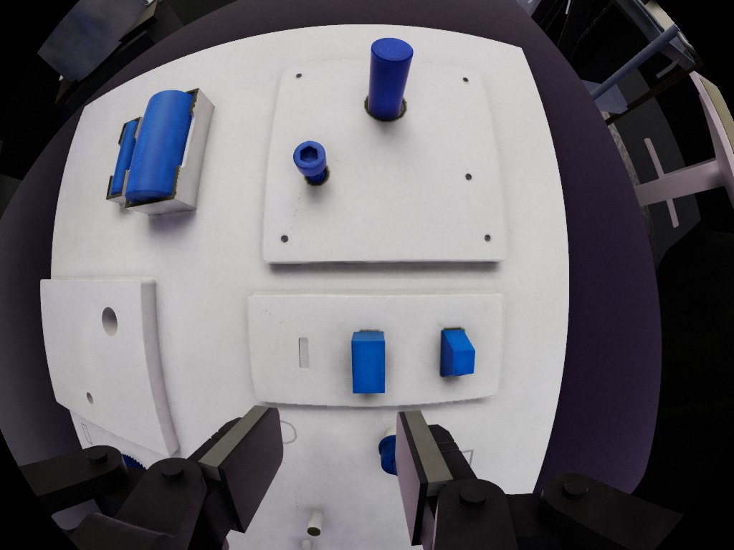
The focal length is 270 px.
the small blue fastener near [303, 159] depth (from camera) (millimetres)	100
the blue small block near [461, 350] depth (from camera) (millimetres)	98
the desk near [651, 190] depth (from camera) (millimetres)	679
the blue rectangular plug near [372, 360] depth (from camera) (millimetres)	97
the large blue cylinder near [158, 170] depth (from camera) (millimetres)	95
the surface at [373, 512] depth (from camera) (millimetres)	121
